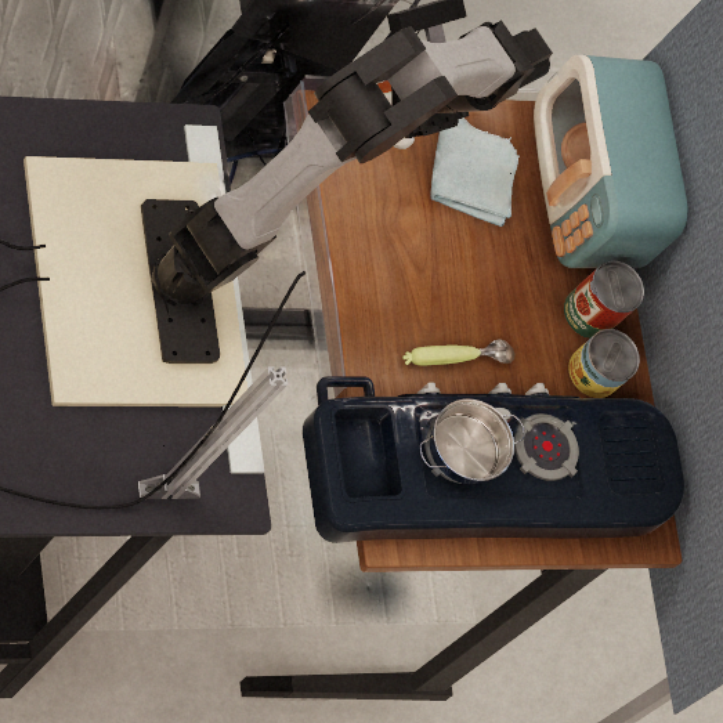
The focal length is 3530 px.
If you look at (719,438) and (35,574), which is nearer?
(719,438)

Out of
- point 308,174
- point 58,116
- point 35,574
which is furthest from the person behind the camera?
point 35,574

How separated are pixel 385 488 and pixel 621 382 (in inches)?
12.97

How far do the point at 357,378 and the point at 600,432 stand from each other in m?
0.305

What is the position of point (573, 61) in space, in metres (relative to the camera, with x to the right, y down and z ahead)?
(0.251, -0.356, 4.196)

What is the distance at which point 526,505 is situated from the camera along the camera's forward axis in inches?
158.77

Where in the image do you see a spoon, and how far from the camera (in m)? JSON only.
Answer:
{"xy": [434, 353], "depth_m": 4.098}

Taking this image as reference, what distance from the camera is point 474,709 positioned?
4737 millimetres

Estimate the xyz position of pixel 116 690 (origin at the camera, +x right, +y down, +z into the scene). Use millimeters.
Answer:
(-316, 424, 4551)

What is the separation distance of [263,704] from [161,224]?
85.3 centimetres

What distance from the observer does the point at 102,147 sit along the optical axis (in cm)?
406.0

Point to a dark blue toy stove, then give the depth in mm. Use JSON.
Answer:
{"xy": [585, 462], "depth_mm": 4085}

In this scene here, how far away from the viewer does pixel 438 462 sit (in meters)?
3.990

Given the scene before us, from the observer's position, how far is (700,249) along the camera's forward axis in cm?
412.5

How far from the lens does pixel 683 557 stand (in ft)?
13.628

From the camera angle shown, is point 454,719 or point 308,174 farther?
point 454,719

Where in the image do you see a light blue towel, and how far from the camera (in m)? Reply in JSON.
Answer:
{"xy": [467, 173], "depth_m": 4.213}

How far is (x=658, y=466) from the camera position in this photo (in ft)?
13.532

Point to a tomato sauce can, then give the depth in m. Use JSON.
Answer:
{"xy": [608, 285], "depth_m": 4.152}

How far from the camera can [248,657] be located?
4640 mm

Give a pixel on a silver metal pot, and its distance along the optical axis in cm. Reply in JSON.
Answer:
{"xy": [474, 436], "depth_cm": 403.4}

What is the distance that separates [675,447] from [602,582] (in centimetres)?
77.6
